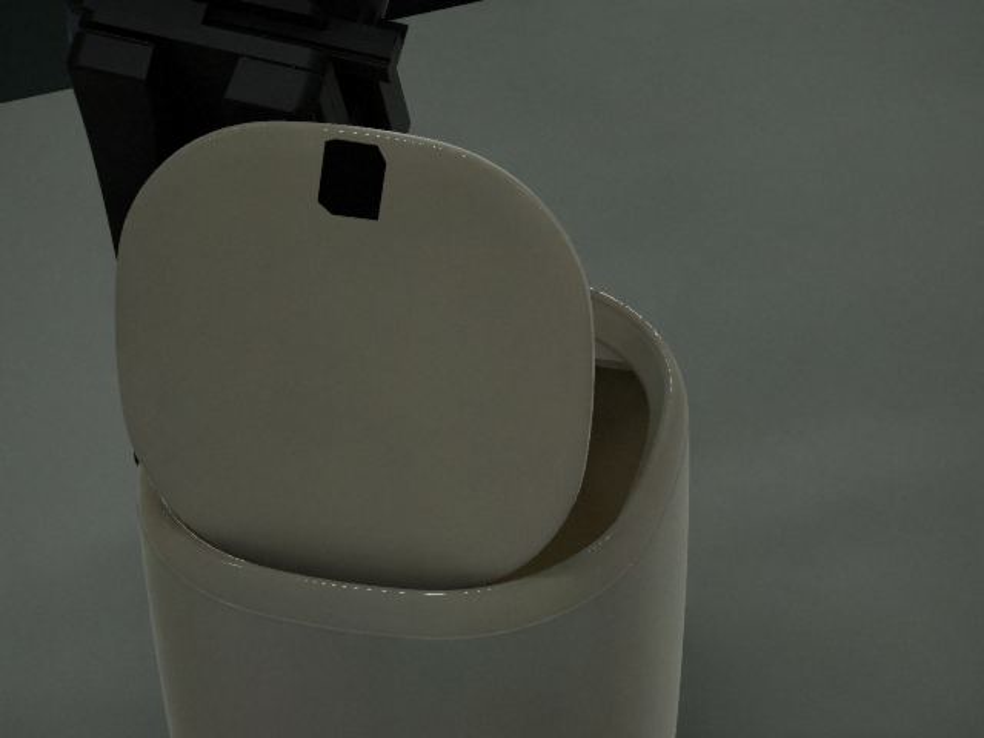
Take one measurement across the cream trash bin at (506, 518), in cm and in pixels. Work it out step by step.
True size: about 13.9 cm
Edges: (126, 429), (688, 429)
Size in pixels = 688 - 126 = 562 px
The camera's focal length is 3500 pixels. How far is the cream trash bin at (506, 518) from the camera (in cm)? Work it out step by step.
Distance = focal length * true size / size in pixels = 3500 * 13.9 / 562 = 86.6 cm
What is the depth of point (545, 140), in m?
1.238
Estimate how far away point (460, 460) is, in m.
0.804
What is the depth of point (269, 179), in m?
0.787
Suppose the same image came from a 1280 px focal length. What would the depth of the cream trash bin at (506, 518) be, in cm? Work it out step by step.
Distance = focal length * true size / size in pixels = 1280 * 13.9 / 562 = 31.7 cm
